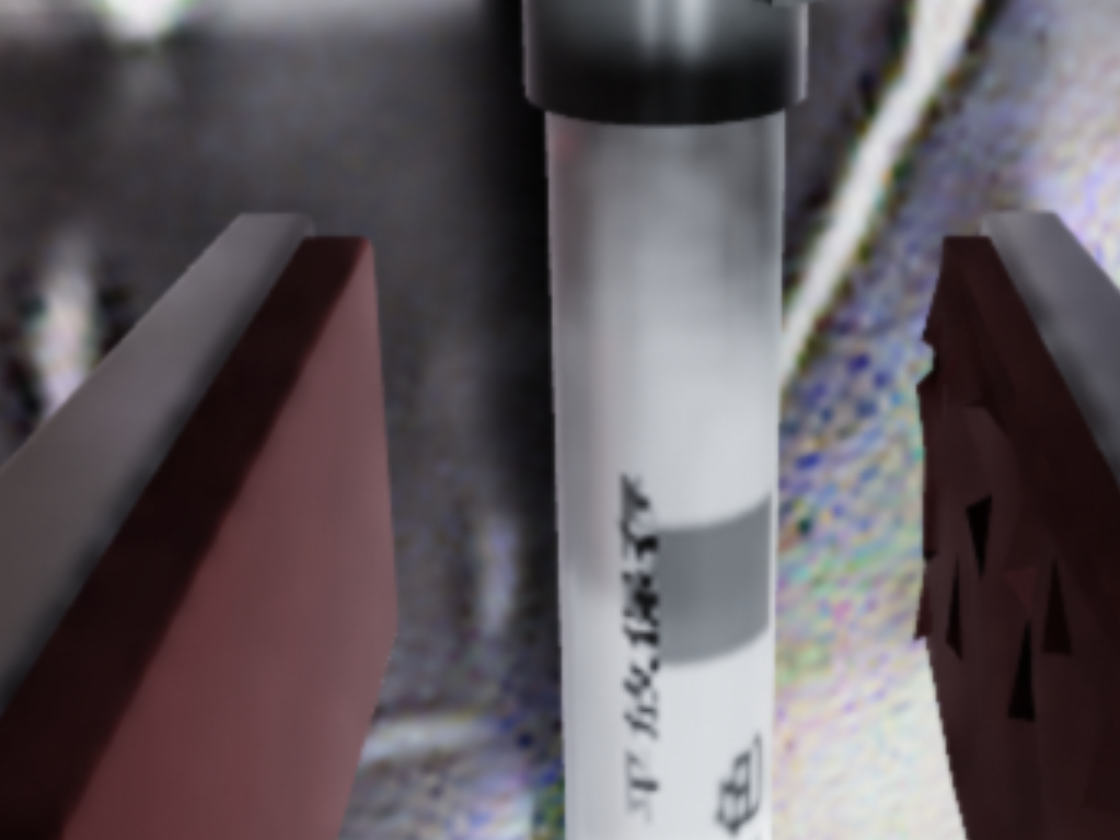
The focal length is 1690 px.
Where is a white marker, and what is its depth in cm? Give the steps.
Position in the image: (625, 375)
Edge pixels: (559, 492), (777, 492)
Apparent size = 777 - 559 = 218 px
Real size ≈ 1.2 cm
Distance from the camera = focal length · real size / apparent size = 1690 · 1.2 / 218 = 9.3 cm
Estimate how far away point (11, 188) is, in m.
0.089
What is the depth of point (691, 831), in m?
0.098
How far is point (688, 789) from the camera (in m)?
0.097
